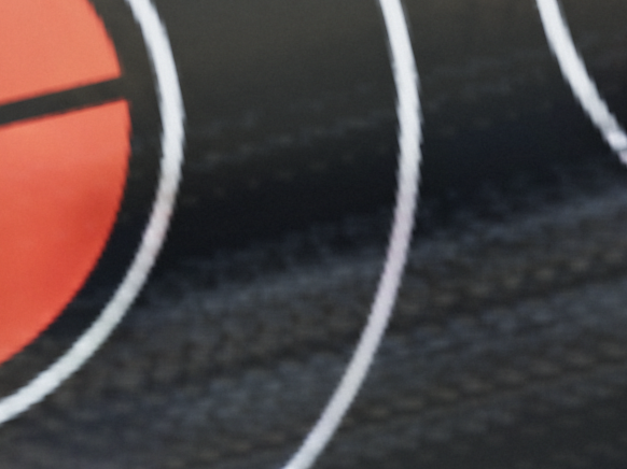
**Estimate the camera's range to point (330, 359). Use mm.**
About 132 mm

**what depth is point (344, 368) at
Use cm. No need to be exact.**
About 13 cm

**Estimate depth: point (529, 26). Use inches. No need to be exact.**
About 5 in

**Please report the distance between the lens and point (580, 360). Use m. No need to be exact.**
About 0.13 m

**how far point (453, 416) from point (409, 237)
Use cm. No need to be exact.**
About 2 cm

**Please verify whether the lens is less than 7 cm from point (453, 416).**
No

